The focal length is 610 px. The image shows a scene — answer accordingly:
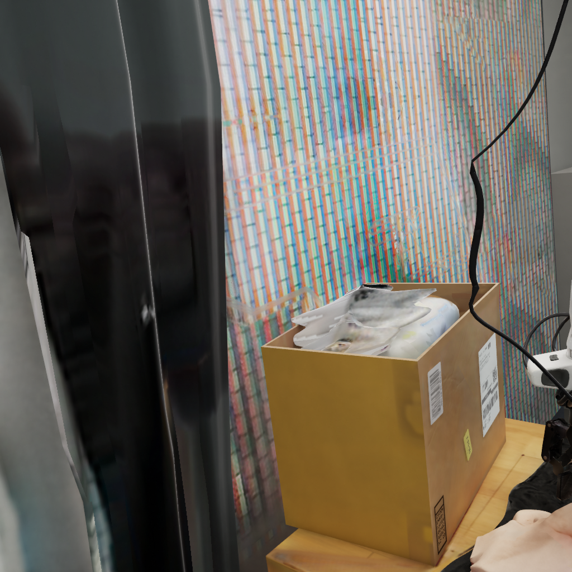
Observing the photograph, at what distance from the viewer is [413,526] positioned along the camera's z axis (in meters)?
0.863

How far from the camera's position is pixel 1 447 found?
0.906m

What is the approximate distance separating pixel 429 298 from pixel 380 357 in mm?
247

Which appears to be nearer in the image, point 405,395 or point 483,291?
point 405,395

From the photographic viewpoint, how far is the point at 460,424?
0.940 metres

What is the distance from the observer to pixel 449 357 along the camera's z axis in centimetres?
89.0

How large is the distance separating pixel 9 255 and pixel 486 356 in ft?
2.564

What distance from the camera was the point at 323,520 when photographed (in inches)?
37.63

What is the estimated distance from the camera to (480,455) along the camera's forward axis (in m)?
1.032

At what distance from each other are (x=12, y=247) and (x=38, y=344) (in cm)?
15.4

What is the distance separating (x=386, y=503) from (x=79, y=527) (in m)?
0.506

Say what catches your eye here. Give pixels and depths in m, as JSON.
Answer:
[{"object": "open cardboard box", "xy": [337, 453], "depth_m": 0.905}]

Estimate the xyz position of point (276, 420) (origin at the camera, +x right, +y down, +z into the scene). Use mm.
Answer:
(-14, 211, 955)

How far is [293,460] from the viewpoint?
958 mm

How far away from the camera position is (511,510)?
94.4 centimetres

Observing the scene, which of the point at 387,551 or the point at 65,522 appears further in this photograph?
the point at 65,522

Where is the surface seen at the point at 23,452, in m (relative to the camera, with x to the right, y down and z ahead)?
(-0.400, 0.254, 0.930)
